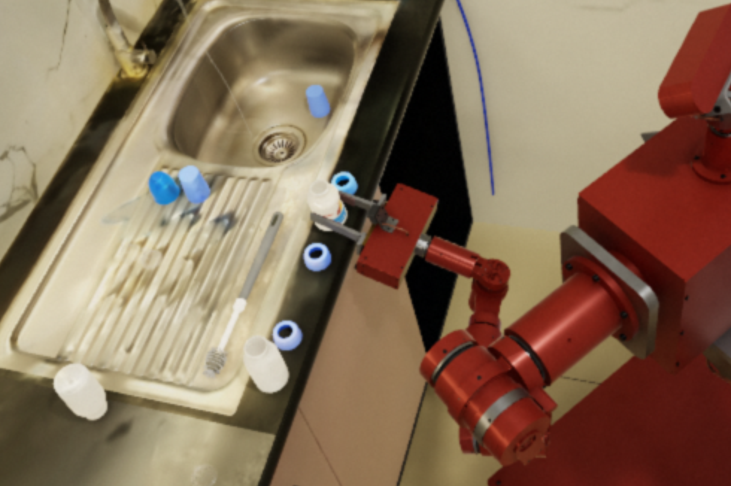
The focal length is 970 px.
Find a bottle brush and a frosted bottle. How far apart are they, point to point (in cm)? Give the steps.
Bottle brush: at (217, 363), depth ~ 149.2 cm
Frosted bottle: at (72, 380), depth ~ 141.9 cm
Gap across the image ~ 19.8 cm
Depth gap = 149.2 - 141.9 = 7.3 cm
Straight-line distance = sqrt(gap across the image**2 + depth gap**2) = sqrt(19.8**2 + 7.3**2) = 21.1 cm
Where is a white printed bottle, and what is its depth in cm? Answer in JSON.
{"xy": [334, 209], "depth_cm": 158.8}
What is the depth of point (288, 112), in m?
2.091
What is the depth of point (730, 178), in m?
1.119
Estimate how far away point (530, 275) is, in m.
2.541
